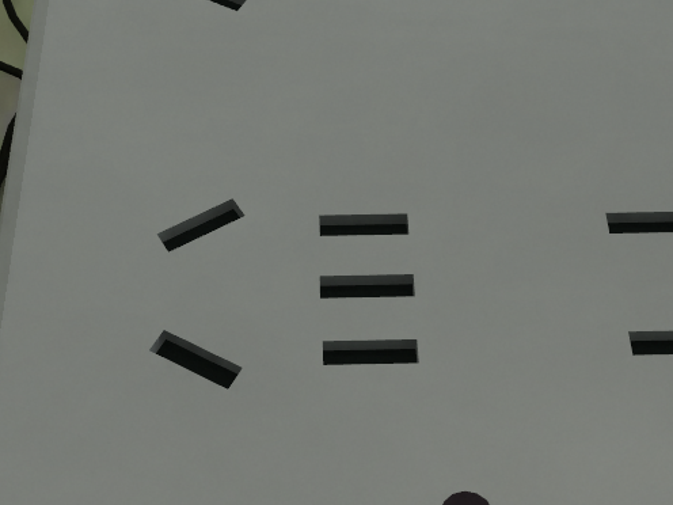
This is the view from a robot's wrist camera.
1. I need the depth offset of the point at (280, 18) relative to the point at (405, 494), please. (Unit: millimeters)
roughly 27 mm
2. Work out how far the point at (171, 447) is from the camera's viewpoint. (Unit: millimeters)
roughly 90 mm
3. What's the distance from my viewpoint to the point at (87, 349), in millimeters?
roughly 94 mm
4. Straight-line distance, the point at (69, 395) to the point at (445, 455), in millimeters?
roughly 28 mm
5. Does the point at (31, 113) lie beyond 170 mm of the camera?
nope
6. At what distance from the camera does the point at (69, 395) appear, in millimeters?
roughly 92 mm
7. i need the depth for the point at (445, 455)
(Unit: millimeters)
roughly 89 mm
8. How far apart are the point at (405, 494) and the point at (171, 447) in real space, point to point, in millimeters?
roughly 17 mm
